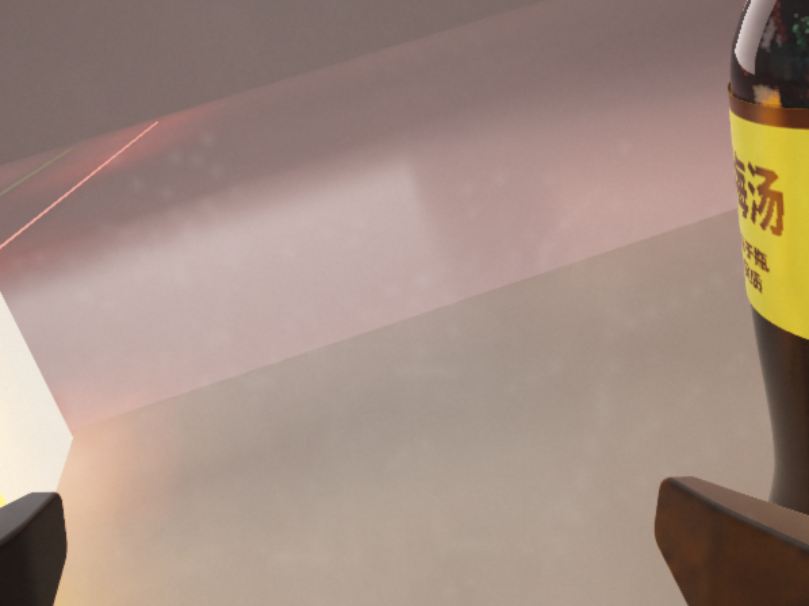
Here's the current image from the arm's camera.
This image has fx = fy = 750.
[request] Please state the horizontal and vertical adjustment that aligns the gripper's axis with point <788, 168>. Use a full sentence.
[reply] The gripper is lined up with point <788, 168> once it moves 7.5 centimetres to the right and 4.8 centimetres up.
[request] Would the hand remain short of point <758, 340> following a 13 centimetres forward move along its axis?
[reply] No
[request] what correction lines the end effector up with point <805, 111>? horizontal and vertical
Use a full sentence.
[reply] Relative to where the gripper currently aims, point <805, 111> lies 7.3 centimetres to the right and 5.8 centimetres up.
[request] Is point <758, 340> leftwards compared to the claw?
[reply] No
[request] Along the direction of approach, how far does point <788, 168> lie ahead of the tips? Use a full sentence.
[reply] The forward distance from the fingertips along the gripper's pointing direction to point <788, 168> is 3.1 centimetres.
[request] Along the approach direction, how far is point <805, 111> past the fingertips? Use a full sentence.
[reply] To be level with point <805, 111>, the gripper must still advance 2.6 centimetres.
